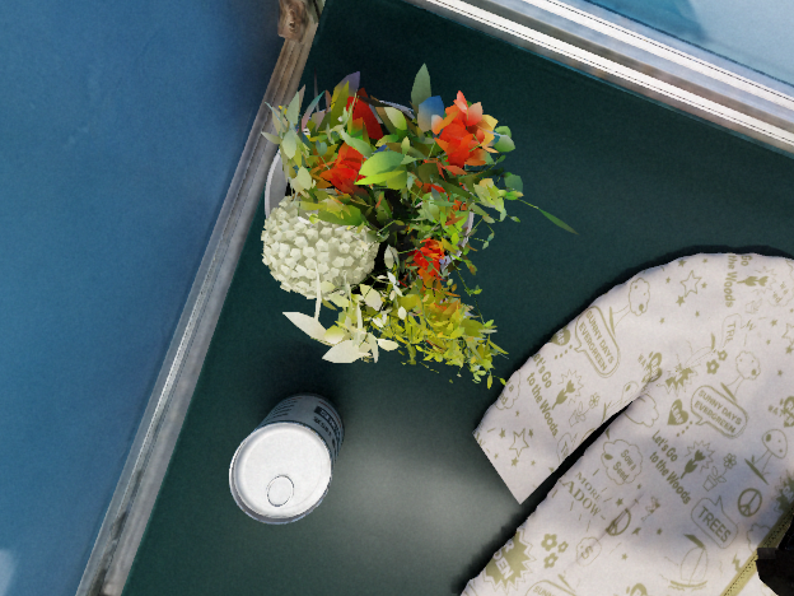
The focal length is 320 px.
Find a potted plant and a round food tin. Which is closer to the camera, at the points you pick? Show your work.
Potted plant: at (392, 228), depth ≈ 16.7 cm
Round food tin: at (293, 437), depth ≈ 24.3 cm
Compare the depths: 16.7 < 24.3
Closer: potted plant
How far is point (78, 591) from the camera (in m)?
0.31
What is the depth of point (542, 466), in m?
0.30
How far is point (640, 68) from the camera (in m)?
0.26
